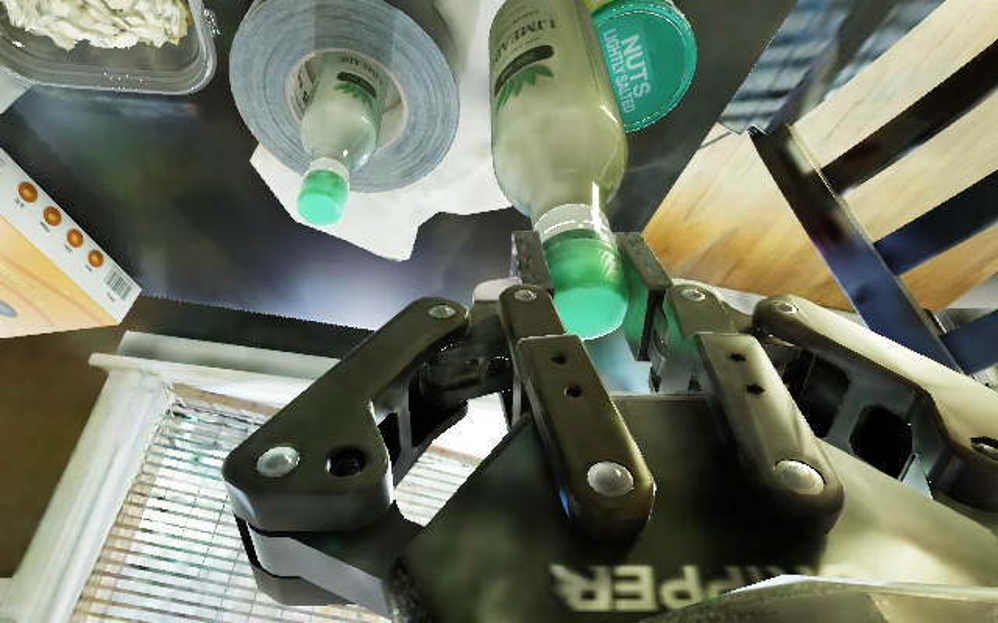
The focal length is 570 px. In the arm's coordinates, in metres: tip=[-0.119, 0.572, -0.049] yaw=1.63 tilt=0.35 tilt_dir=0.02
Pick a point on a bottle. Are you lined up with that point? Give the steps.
Bottle: at (534, 154)
Going straight down, the gripper lands at: (569, 237)
Error right in the picture ≈ -0.011 m
Error up in the picture ≈ 0.015 m
Picture right, in the arm's axes = (cos(yaw), sin(yaw)) = (cos(1.63), sin(1.63)) = (-0.059, 0.998)
Picture up, in the arm's axes = (-sin(yaw), cos(yaw)) = (-0.998, -0.059)
Move = error right * picture right + error up * picture up = -0.011 * (-0.059, 0.998) + 0.015 * (-0.998, -0.059) = (-0.014, -0.012) m
Goal = tip + move = (-0.119, 0.572) + (-0.014, -0.012) = (-0.133, 0.560) m
Length of the move = sqrt((-0.014)^2 + (-0.012)^2) = 0.018 m
Lined up (within 0.02 m)? 0.018 < 0.02, so yes
